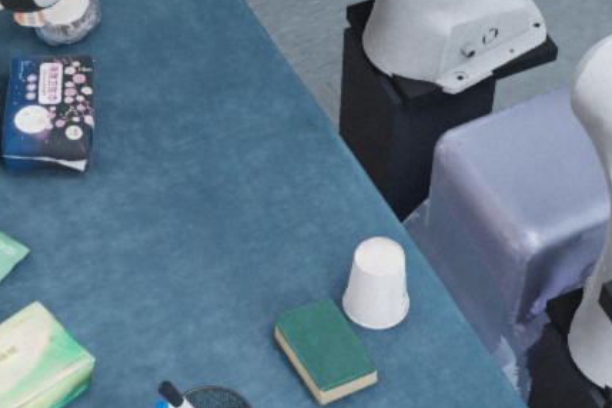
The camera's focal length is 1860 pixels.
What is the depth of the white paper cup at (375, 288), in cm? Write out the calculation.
Real span ≈ 10.3 cm
Edges: (375, 236), (375, 329)
Span in the image = 329 - 236 = 93 px
Distance from the camera = focal length × real span / span in the image = 1860 × 10.3 / 93 = 206.0 cm
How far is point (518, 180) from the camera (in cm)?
211.1
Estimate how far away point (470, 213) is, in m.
2.138
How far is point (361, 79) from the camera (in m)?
2.301
